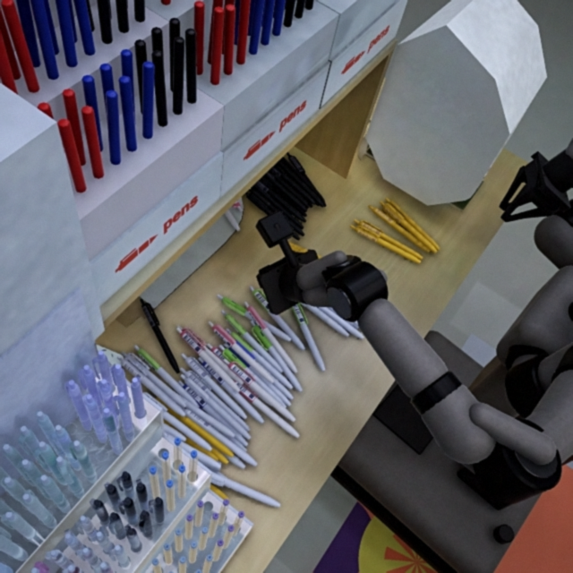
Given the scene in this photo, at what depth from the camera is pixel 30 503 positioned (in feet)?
1.84

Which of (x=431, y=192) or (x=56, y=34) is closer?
(x=56, y=34)

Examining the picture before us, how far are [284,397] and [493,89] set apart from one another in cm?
56.3

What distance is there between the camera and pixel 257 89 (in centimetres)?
68.9

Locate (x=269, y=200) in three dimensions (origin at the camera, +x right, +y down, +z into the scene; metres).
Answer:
(-0.031, -0.159, 1.174)

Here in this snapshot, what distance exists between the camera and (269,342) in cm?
102.9

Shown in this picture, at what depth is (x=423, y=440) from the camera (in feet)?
5.09

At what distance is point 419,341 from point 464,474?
84.5 centimetres

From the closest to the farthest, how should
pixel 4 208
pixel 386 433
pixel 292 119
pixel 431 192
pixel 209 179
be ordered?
1. pixel 4 208
2. pixel 209 179
3. pixel 292 119
4. pixel 431 192
5. pixel 386 433

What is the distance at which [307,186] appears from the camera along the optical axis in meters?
1.20

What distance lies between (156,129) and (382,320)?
1.166 ft

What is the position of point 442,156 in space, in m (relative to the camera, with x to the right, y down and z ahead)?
(0.268, -0.223, 1.083)

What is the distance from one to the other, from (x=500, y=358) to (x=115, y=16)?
83.0 cm

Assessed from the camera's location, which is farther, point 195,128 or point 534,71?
point 534,71

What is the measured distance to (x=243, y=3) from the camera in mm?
617

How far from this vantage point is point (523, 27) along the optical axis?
992mm

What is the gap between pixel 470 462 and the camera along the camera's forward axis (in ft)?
2.44
